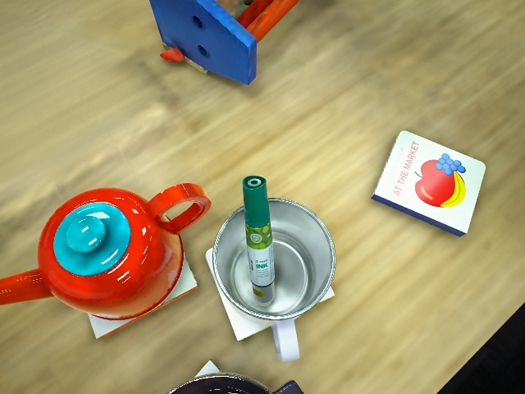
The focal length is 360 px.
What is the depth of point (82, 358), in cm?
32.9
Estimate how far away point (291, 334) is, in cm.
24.9
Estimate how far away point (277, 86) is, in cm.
44.7
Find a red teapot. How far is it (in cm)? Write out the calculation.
Location: (159, 265)
Opposite edges: (102, 187), (109, 320)
Size in pixels = √((109 - 102)² + (320 - 187)²) = 133 px
Physical size ≈ 11.0 cm
Depth = focal length · physical size / size in pixels = 360 · 11.0 / 133 = 29.8 cm
